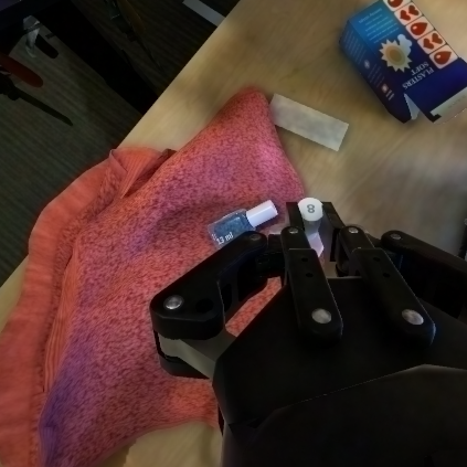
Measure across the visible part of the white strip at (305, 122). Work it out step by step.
True size ≈ 3.6 cm
Opposite edges: (300, 135), (312, 108)
Size in the image = √((312 − 300)² + (135 − 108)²) = 30 px
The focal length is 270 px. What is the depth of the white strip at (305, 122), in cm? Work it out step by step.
Distance from the camera = focal length × true size ÷ size in the image = 270 × 3.6 ÷ 30 = 32.4 cm
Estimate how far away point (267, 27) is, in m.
0.330
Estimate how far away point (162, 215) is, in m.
0.267
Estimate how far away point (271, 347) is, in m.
0.073
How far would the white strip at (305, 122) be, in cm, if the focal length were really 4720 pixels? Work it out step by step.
Distance from the camera = focal length × true size ÷ size in the image = 4720 × 3.6 ÷ 30 = 566.4 cm
